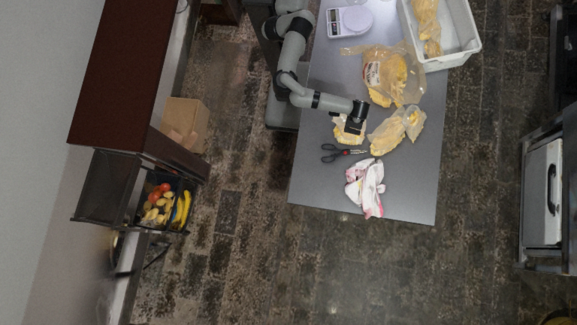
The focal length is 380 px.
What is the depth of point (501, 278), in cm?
231.5
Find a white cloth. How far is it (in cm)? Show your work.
Pixel: (357, 186)
Endpoints: (365, 157), (365, 217)
Size in pixels = 217 - 157 = 60 px
True size ≈ 26.6 cm
Distance = focal length · true size / size in pixels = 380 · 26.6 / 60 = 168.5 cm
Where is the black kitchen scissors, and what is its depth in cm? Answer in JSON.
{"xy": [345, 152], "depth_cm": 172.2}
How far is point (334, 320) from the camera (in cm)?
238.3
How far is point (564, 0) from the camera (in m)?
2.434
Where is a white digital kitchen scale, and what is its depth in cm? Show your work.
Pixel: (342, 16)
Endpoints: (326, 23), (373, 19)
Size in pixels = √((373 - 326)² + (23 - 19)²) = 47 px
True size ≈ 22.6 cm
Distance = focal length · true size / size in pixels = 380 · 22.6 / 47 = 182.7 cm
